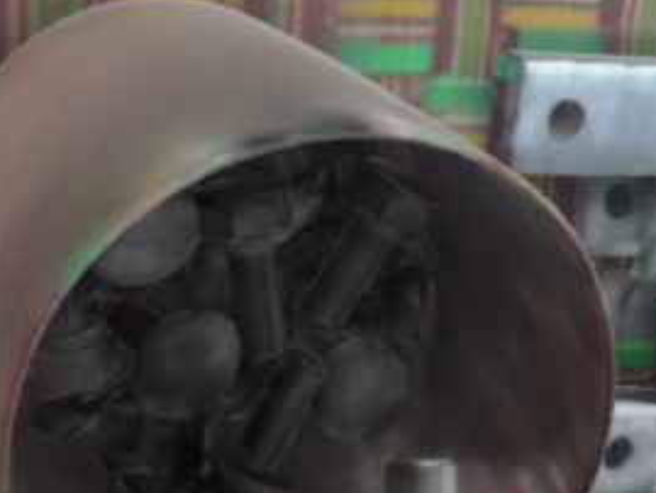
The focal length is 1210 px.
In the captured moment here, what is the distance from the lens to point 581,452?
0.226 meters

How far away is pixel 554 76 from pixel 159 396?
0.146m

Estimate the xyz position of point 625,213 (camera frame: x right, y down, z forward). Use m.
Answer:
(0.091, -0.010, 0.368)

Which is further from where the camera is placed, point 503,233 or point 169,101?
point 503,233

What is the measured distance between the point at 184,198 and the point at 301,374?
0.155 ft

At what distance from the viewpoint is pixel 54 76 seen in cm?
25.0

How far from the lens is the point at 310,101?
0.646ft

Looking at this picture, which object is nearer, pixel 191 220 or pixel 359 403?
pixel 191 220

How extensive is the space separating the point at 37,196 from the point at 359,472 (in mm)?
113

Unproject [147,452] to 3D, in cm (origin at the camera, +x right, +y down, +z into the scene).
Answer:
(-3.7, 4.2, 24.6)

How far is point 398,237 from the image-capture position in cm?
25.2

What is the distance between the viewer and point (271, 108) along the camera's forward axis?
0.194 metres

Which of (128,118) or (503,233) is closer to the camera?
(128,118)

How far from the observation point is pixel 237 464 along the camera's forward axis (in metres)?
0.263

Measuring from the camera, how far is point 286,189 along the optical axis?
25.0cm

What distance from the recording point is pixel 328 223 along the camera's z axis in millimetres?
274

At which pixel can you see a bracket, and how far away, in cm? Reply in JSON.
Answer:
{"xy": [525, 125], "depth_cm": 32.6}

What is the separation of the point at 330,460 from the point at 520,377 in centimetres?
6.3
